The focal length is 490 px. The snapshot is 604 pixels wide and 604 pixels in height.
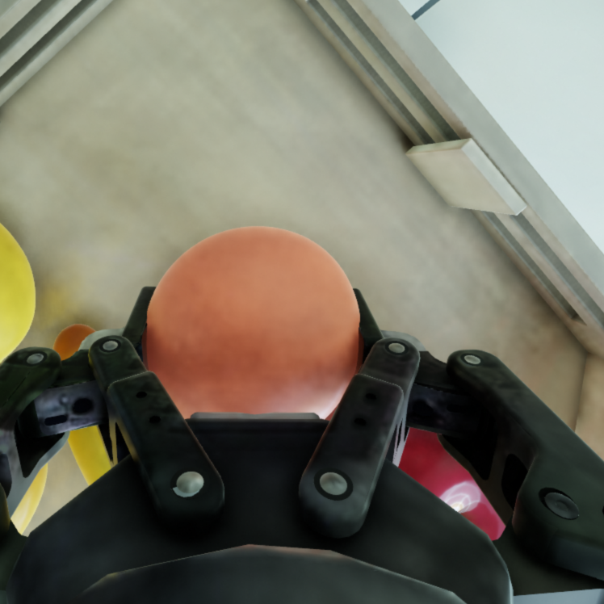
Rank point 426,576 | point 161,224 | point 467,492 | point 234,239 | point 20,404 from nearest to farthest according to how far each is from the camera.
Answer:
point 426,576, point 20,404, point 234,239, point 467,492, point 161,224

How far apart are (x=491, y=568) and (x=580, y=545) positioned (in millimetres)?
17

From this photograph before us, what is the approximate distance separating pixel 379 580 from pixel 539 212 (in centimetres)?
14.8

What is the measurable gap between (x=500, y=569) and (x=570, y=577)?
0.016m

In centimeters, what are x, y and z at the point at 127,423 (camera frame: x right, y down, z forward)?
(-3.7, 2.4, 10.4)

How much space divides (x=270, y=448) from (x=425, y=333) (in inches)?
5.48

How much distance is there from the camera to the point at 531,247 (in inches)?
7.93

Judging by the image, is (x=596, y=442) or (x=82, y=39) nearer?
(x=82, y=39)

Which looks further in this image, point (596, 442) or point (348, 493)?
point (596, 442)

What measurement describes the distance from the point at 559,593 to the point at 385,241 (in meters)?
0.143

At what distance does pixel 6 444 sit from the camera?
11.1cm

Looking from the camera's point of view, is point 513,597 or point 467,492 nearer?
point 513,597

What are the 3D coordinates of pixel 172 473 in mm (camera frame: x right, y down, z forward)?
(-24, 30, 94)

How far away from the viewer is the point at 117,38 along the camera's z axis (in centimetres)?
17.8

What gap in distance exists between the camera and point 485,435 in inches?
5.92

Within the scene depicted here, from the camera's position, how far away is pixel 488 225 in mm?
219

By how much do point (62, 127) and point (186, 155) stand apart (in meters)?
0.052

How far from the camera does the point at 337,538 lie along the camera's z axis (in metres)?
0.093

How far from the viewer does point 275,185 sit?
0.205 m

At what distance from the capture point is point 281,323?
136 millimetres

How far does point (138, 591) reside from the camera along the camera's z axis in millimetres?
57

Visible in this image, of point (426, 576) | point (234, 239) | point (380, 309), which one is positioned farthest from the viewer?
point (380, 309)

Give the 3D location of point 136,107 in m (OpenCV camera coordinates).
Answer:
(-0.068, -0.080, 0.187)
